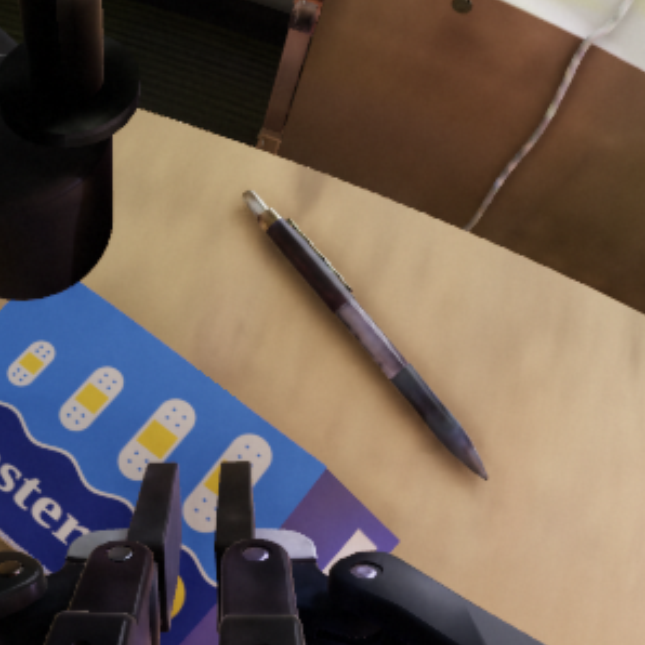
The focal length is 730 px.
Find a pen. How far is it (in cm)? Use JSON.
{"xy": [280, 226], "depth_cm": 26.8}
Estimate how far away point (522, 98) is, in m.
0.48
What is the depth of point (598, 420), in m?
0.27
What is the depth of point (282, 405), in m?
0.25
